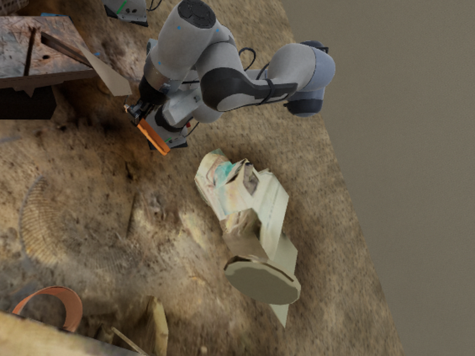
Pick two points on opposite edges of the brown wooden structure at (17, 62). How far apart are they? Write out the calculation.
Real size ≈ 27.6 cm
Edge pixels: (17, 16), (17, 119)
Size in pixels = 119 - 16 = 103 px
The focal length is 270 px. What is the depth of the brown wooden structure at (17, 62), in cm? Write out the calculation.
Depth = focal length · real size / size in pixels = 270 · 27.6 / 103 = 72.3 cm
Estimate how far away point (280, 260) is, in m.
1.202
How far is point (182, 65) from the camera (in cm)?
54.1
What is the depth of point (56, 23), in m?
0.762
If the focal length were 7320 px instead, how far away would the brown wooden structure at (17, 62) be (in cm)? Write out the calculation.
Depth = focal length · real size / size in pixels = 7320 · 27.6 / 103 = 1961.5 cm
